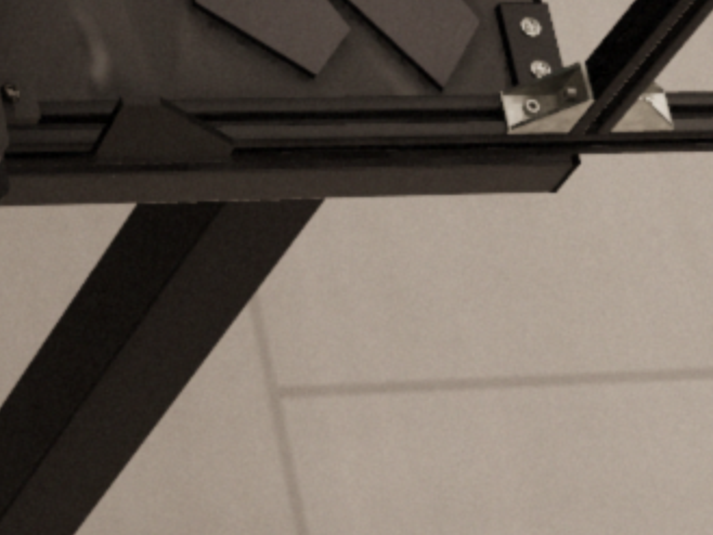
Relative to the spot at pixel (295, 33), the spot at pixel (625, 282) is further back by 0.92 metres.
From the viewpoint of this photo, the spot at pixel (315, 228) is 2.61 metres away.
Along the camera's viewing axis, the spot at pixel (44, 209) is 2.55 metres out.
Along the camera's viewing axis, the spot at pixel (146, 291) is 1.95 metres out.
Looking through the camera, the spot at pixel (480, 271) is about 2.64 metres away.
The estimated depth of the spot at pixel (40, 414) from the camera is 2.09 metres.
